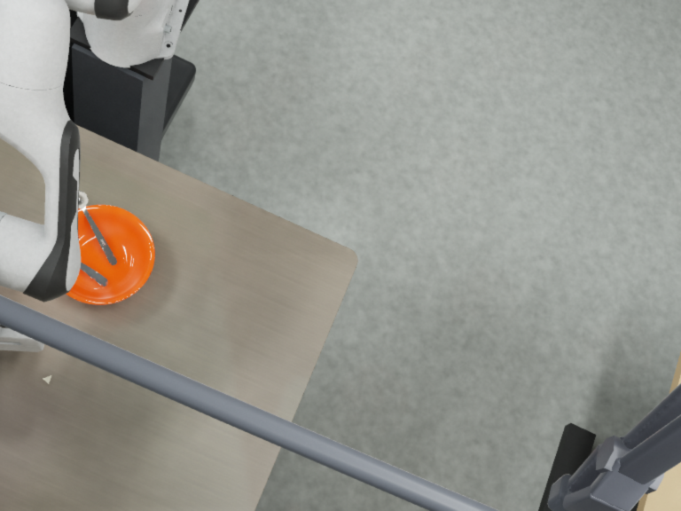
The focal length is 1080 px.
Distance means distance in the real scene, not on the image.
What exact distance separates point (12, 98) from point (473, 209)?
170.1cm

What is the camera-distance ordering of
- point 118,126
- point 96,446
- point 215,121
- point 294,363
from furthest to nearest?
point 215,121 > point 118,126 > point 294,363 > point 96,446

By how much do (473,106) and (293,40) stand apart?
51.9 centimetres

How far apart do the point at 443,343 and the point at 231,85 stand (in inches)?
34.06

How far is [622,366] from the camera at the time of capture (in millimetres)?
2768

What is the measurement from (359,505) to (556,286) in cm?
78.3

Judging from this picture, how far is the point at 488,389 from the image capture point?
266.9 centimetres

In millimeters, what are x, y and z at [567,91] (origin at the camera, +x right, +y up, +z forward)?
(640, 461, 3033)

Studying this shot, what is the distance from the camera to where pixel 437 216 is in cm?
280.7

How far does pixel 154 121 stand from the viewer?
7.366 ft

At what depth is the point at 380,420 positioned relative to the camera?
2.58 m

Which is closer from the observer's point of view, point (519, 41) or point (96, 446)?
point (96, 446)

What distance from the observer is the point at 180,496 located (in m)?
1.70

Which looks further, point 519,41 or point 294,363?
point 519,41

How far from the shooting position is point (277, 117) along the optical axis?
2.81m

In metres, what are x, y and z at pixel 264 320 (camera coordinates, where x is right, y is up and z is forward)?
(-0.129, -0.111, 1.829)

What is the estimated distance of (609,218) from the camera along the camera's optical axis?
291.6 centimetres
